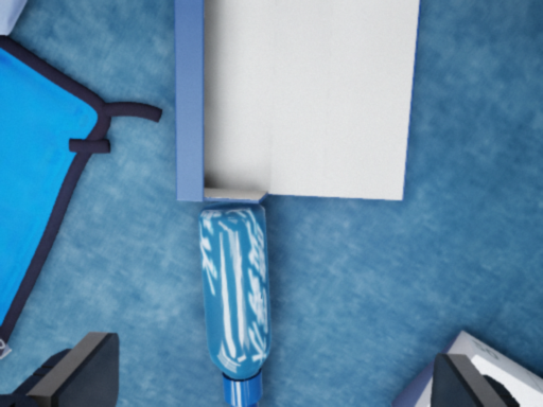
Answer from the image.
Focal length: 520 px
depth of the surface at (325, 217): 34 centimeters
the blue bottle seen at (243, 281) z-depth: 31 centimeters
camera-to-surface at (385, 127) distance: 32 centimeters
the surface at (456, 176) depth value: 33 centimeters
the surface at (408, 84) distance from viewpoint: 31 centimeters
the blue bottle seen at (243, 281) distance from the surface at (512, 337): 19 centimeters
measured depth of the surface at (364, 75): 32 centimeters
